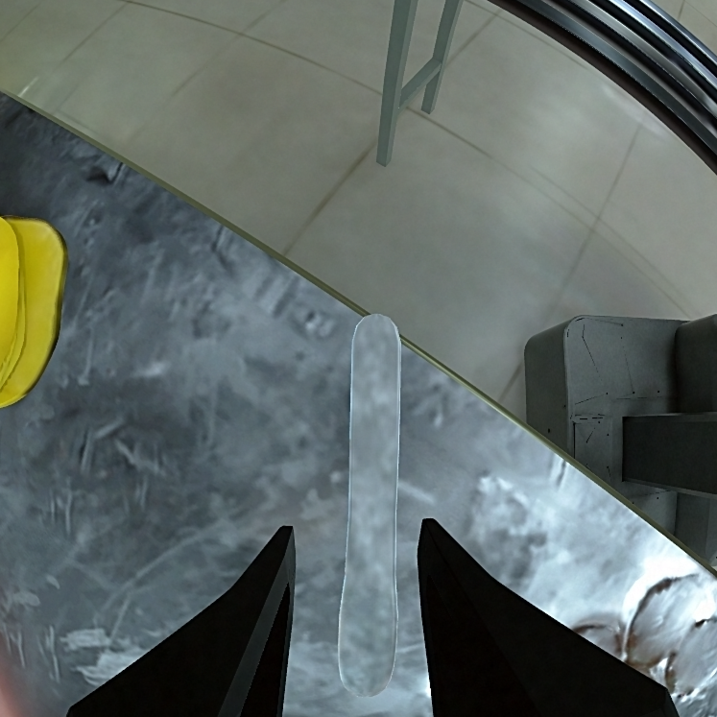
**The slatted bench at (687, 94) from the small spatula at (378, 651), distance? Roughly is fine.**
About 72 cm

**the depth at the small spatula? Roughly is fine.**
About 13 cm

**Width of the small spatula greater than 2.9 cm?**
Nope

